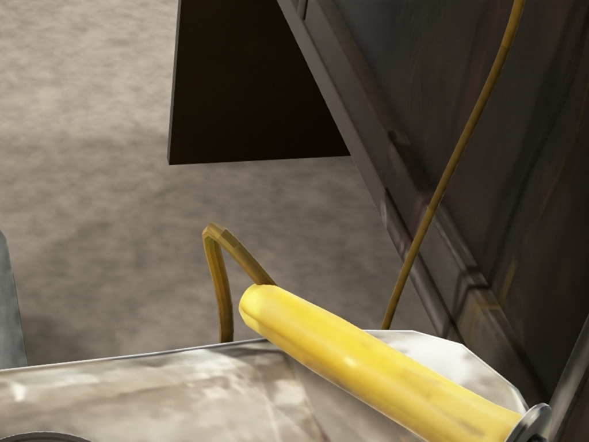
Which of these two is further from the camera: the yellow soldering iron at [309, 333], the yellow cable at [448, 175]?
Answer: the yellow cable
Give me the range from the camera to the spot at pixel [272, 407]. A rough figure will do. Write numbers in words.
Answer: thirty-two centimetres
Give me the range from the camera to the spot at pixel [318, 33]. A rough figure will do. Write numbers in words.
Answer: ninety-four centimetres
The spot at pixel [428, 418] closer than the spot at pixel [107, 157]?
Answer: yes
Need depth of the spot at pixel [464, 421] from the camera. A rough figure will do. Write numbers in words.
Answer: thirty centimetres
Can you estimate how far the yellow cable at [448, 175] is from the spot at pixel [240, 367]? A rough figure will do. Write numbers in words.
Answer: thirty centimetres
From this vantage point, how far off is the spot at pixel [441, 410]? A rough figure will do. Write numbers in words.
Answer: thirty centimetres
